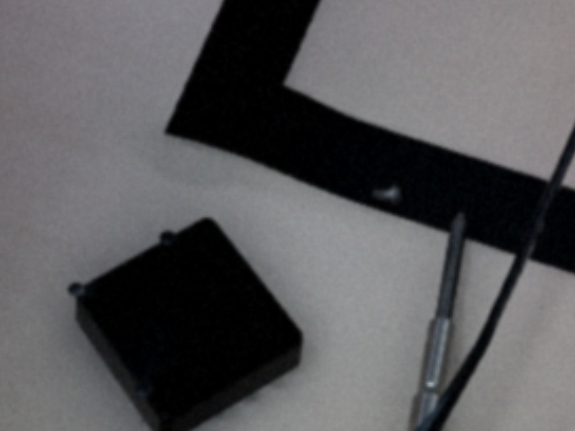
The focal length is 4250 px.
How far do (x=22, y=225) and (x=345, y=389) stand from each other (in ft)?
0.217

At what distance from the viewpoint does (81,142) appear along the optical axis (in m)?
0.765

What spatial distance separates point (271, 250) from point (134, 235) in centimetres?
2.5

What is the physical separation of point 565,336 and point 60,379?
0.089 m

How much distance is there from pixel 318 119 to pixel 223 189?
0.93 inches

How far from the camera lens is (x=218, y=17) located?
0.784 meters

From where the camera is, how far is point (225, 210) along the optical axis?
0.758 m

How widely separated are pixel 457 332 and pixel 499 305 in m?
0.041

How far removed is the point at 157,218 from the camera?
757mm

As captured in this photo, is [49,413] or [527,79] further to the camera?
[527,79]

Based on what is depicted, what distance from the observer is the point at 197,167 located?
0.764 m

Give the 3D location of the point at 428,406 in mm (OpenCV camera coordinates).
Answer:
(24, 33, 728)

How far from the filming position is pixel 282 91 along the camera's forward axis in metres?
0.774

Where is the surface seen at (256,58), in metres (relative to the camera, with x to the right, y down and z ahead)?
(-0.006, -0.029, 0.779)

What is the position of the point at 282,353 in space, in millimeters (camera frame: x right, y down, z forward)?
(-1, 24, 731)

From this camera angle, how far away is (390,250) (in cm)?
75.5

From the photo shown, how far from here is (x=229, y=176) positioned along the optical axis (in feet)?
2.503

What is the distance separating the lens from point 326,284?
2.461 feet
